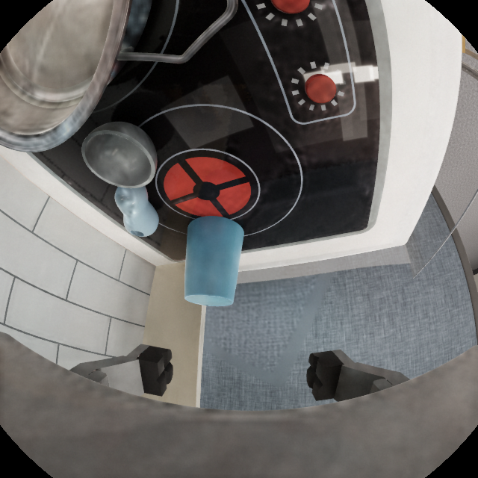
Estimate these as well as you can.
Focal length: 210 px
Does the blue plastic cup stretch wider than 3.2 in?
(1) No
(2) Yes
(1) No
